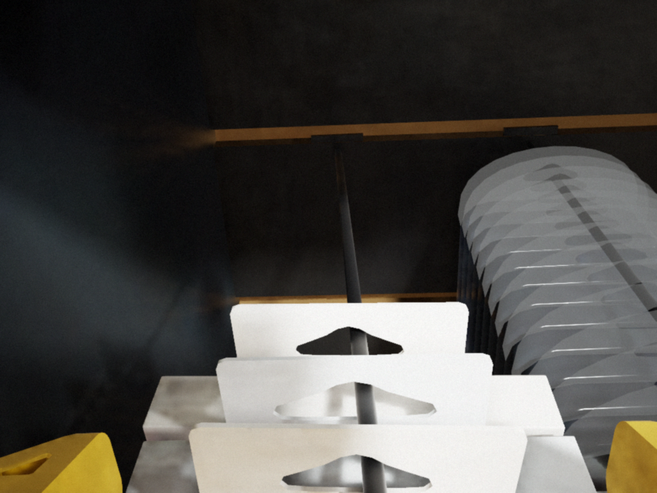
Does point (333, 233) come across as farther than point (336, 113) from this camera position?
Yes

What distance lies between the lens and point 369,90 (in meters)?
0.29

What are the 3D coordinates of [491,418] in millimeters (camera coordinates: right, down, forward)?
(34, 36, 126)

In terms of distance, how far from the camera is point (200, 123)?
0.29 m

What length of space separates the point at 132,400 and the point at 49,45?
0.11 m

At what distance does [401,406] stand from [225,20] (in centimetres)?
21.2

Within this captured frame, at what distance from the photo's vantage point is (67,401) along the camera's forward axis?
0.499 ft

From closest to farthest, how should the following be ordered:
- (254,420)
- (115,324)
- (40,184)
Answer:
1. (254,420)
2. (40,184)
3. (115,324)

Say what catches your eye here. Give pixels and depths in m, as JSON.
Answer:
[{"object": "black display hook", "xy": [350, 266], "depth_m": 0.165}]

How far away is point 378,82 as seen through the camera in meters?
0.29

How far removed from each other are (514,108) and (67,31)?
0.683 feet

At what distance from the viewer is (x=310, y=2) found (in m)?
0.27

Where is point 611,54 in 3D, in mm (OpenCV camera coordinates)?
(130, -88, 280)

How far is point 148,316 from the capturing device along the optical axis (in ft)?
0.69

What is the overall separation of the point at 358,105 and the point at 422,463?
22.7 cm

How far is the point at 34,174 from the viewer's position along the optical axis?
140 millimetres

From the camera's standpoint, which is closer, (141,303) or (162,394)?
(162,394)

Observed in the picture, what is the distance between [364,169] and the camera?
311 millimetres
